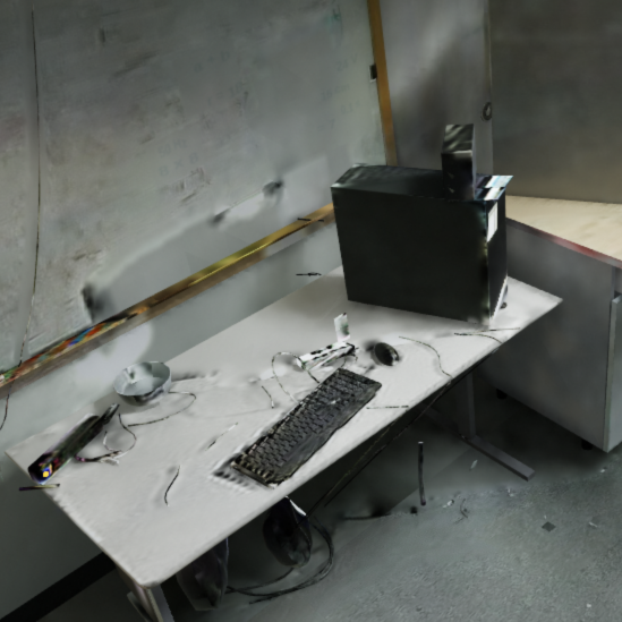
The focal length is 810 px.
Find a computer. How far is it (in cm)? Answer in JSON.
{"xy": [428, 250], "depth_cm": 241.1}
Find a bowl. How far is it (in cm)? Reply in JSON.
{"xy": [153, 381], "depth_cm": 247.0}
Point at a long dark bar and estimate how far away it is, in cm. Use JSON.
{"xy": [70, 439], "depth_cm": 224.1}
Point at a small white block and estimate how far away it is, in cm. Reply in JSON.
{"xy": [341, 326], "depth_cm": 235.7}
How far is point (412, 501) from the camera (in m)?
2.845
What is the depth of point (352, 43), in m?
2.644
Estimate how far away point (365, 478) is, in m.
2.969
